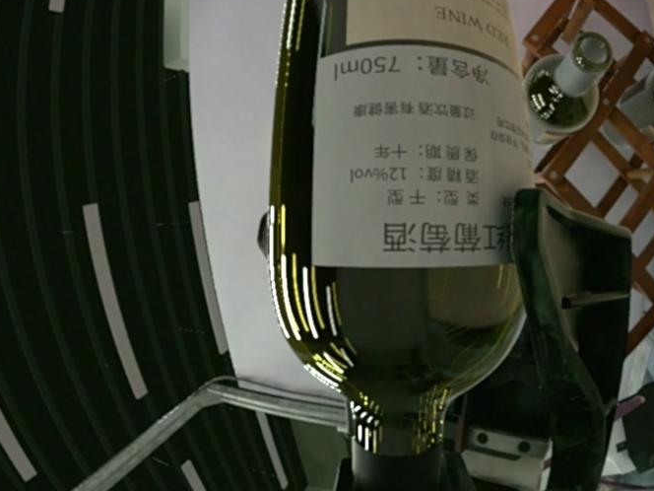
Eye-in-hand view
I'd like to know which is nearer the camera: the spot at pixel column 596, row 396 or the brown wooden wine rack seen at column 643, row 284. -> The spot at pixel column 596, row 396
which one closer to camera, the spot at pixel column 362, row 48 or the dark green wine bottle seen at column 552, row 107? -> The spot at pixel column 362, row 48
between the spot at pixel column 531, row 285 and the spot at pixel column 490, row 447 which is further from camera -> The spot at pixel column 490, row 447
Please report the distance between the lens and the spot at pixel column 421, row 68. I need it in millimetres. -> 65 mm
More than 160 mm between the camera and the spot at pixel column 344, row 207? (yes/no) -> No
please estimate depth for the spot at pixel column 368, row 51
I need it in millimetres. -> 67 mm
